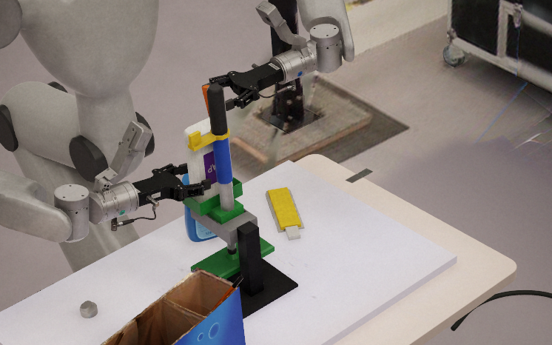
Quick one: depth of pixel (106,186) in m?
1.89 metres
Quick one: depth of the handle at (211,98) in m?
1.91 metres
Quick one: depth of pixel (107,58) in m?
2.07 metres
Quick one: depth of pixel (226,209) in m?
2.05 metres
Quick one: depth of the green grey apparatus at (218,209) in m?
2.06 metres
